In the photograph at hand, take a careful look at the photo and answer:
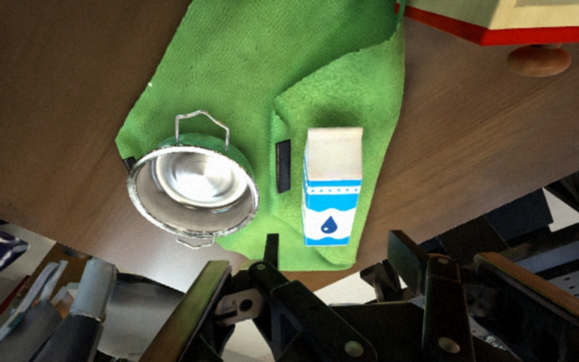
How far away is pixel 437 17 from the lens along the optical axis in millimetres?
101

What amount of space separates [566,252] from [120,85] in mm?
443

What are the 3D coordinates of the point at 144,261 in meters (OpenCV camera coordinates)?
(-0.184, 0.102, 0.322)

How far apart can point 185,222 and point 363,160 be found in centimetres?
16.7

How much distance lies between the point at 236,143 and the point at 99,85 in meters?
0.103

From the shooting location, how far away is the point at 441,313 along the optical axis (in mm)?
79

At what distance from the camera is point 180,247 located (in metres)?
0.302

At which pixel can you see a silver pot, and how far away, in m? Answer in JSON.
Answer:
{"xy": [194, 180], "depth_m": 0.227}

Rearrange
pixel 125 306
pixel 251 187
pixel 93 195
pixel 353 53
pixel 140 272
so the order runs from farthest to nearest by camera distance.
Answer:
pixel 125 306, pixel 140 272, pixel 93 195, pixel 251 187, pixel 353 53

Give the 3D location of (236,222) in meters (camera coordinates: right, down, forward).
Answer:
(-0.048, 0.037, 0.229)

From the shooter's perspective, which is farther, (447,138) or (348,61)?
(447,138)

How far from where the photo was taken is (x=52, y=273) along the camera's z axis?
77.1cm

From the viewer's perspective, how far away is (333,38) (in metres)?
0.161

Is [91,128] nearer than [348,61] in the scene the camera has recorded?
No

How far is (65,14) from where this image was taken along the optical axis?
15.5cm

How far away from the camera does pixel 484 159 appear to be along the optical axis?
22.0cm

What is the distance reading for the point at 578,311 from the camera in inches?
3.12

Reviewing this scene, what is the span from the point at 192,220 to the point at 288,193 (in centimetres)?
9.4
